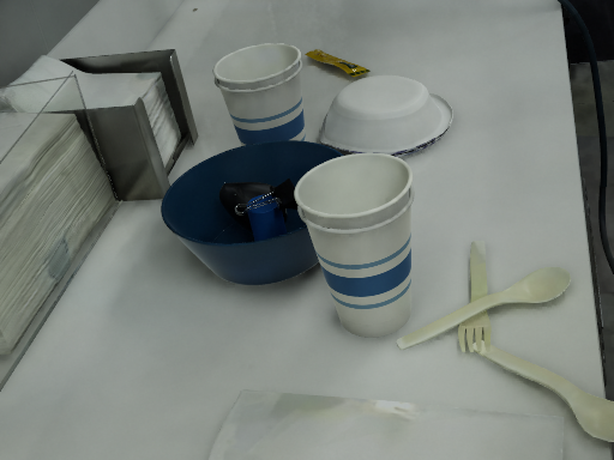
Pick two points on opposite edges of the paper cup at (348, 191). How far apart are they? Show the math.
Real size ≈ 8.7 cm
Edges: (294, 191), (408, 191)
Apparent size = 408 - 294 = 114 px
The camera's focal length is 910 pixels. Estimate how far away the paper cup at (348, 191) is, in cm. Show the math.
Depth = focal length · real size / apparent size = 910 · 8.7 / 114 = 69.4 cm
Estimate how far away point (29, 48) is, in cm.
105.7
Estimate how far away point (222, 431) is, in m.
0.659
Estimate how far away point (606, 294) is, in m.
2.020
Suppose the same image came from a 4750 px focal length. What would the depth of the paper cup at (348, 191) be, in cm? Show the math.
Depth = focal length · real size / apparent size = 4750 · 8.7 / 114 = 362.5 cm
